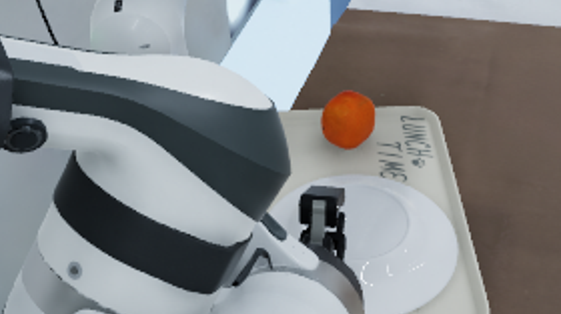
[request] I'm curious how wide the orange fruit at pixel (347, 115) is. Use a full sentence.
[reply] For the orange fruit at pixel (347, 115), the width is 73 mm.
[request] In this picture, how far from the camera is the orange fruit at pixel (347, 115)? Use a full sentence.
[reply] From the viewpoint of this photo, the orange fruit at pixel (347, 115) is 911 mm away.
